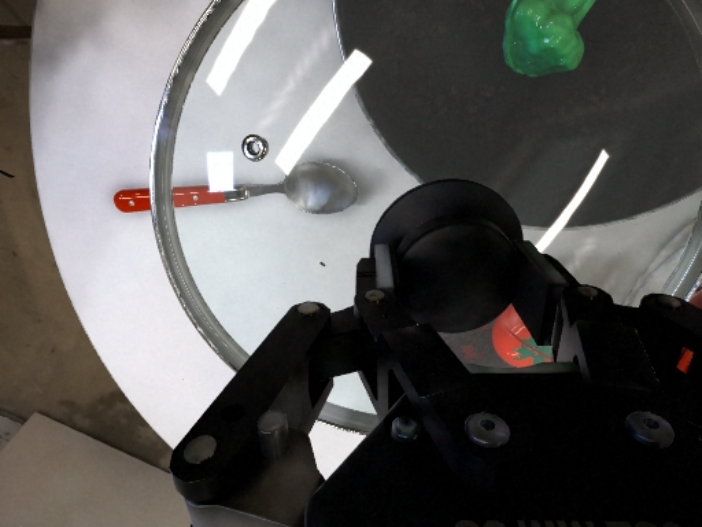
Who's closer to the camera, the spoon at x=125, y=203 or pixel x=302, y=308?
pixel x=302, y=308
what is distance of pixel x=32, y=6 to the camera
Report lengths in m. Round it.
about 0.94 m
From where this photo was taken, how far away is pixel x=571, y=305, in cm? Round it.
about 12 cm
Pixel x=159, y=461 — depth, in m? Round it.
about 1.55 m
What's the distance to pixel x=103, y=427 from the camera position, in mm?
about 1485 mm
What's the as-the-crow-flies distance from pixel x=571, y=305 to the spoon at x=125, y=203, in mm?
about 330 mm
